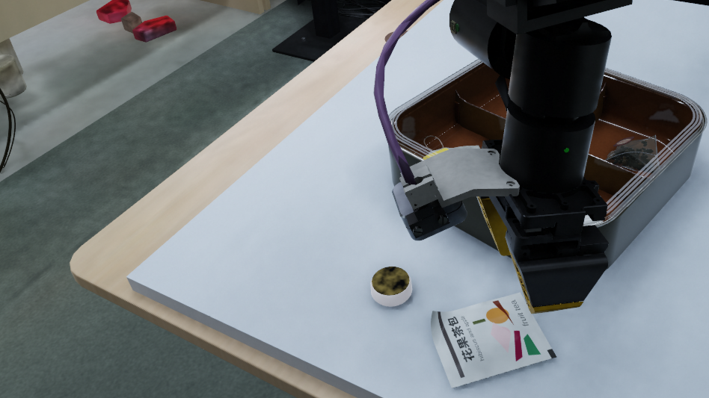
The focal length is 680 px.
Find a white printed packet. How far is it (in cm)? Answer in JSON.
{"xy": [473, 334], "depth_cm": 54.8}
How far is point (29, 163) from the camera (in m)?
1.802
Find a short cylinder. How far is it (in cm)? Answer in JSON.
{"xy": [393, 292], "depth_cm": 57.9}
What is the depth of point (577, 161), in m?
0.436
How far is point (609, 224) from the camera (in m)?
0.562
